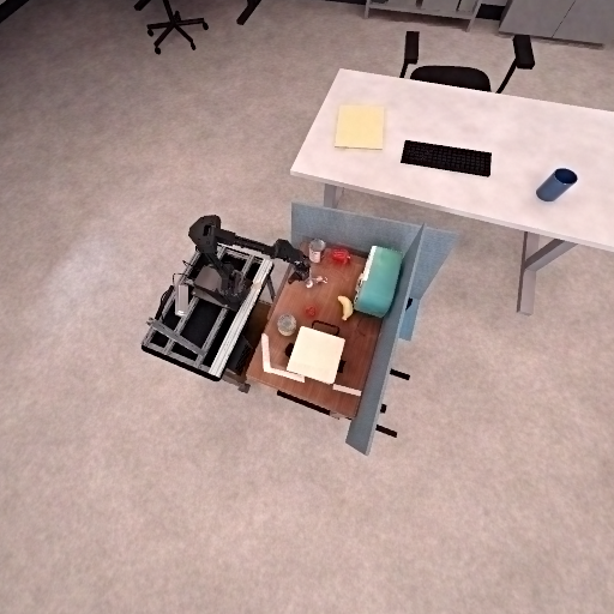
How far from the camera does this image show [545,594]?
1.319 m

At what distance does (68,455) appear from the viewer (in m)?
1.486

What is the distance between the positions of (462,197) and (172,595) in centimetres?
214.5

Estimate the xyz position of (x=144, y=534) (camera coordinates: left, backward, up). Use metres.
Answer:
(0.797, -1.368, -1.102)

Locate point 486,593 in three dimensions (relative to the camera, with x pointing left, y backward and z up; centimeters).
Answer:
(-76.4, -131.6, -123.3)

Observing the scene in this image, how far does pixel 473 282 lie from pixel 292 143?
1714mm

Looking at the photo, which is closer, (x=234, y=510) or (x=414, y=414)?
(x=234, y=510)

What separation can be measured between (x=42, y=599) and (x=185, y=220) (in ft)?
7.068

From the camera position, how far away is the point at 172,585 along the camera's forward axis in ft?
4.268

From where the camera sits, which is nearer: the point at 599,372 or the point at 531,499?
the point at 531,499

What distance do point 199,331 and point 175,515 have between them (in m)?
1.011

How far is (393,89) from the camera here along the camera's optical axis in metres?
1.442

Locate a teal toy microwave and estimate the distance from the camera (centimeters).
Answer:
(374, 274), 96.6 centimeters

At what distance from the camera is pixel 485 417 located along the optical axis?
1570mm

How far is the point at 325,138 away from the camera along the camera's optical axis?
1324 mm

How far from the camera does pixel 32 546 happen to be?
1.343 m

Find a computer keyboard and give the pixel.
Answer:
(429, 156)

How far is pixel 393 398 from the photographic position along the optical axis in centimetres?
160.2

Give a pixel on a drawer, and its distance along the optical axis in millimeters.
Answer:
(320, 351), 921 millimeters

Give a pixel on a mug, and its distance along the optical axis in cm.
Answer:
(554,190), 112.4 cm
